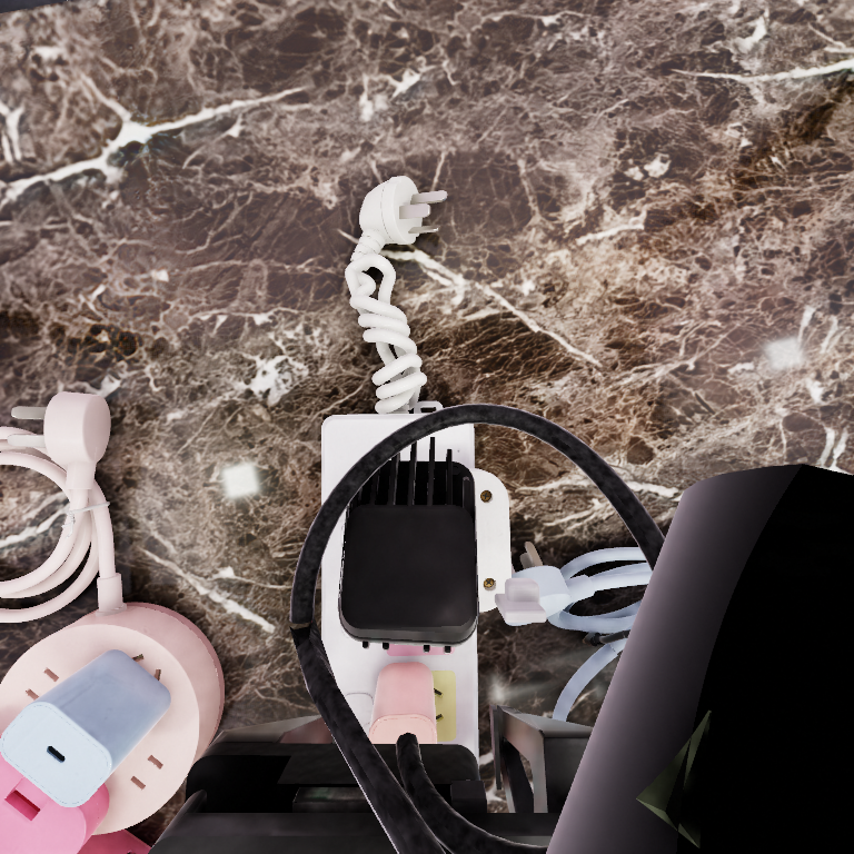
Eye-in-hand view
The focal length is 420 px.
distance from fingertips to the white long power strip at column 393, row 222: 237 mm
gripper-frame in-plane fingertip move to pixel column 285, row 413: left by 77 mm; up by 140 mm
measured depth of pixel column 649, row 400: 252 mm
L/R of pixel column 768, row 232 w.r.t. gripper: right
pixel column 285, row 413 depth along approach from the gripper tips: 47 mm
